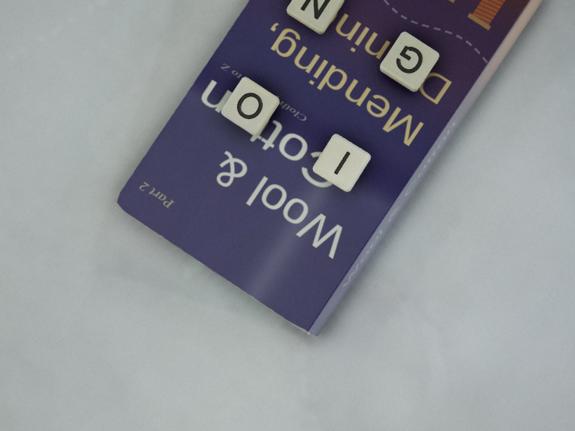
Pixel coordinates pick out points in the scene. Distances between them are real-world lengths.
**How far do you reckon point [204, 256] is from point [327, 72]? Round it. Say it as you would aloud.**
Ten centimetres.

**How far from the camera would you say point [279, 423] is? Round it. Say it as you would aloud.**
Forty-nine centimetres.

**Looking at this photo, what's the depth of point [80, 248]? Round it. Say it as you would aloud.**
Forty-nine centimetres.

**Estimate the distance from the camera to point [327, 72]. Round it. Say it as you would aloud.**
Forty-six centimetres.

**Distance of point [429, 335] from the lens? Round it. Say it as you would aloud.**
Forty-nine centimetres.

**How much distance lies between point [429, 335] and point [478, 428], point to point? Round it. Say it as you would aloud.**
Five centimetres.

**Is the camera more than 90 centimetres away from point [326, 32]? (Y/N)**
N.

